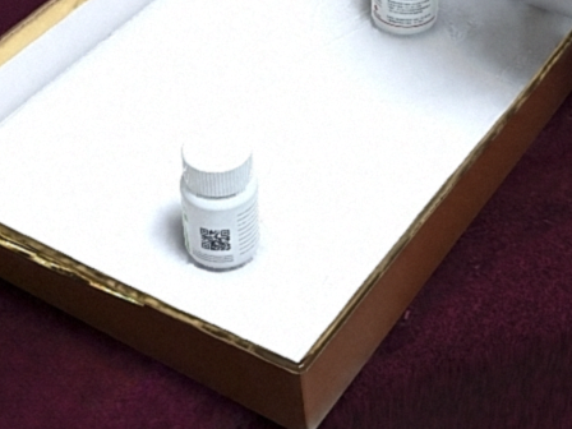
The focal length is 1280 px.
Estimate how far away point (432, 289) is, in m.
0.56
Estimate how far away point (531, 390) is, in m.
0.59
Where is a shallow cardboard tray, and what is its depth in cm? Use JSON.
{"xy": [263, 35], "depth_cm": 68.8}
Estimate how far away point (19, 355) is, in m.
0.52
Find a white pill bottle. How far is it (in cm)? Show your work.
Location: (217, 244)
Edge pixels: (184, 221), (260, 216)
Span in pixels = sqrt((260 - 184)^2 + (221 - 216)^2) = 76 px
True span: about 3.3 cm
Distance = focal length * true span / span in pixels = 1280 * 3.3 / 76 = 55.6 cm
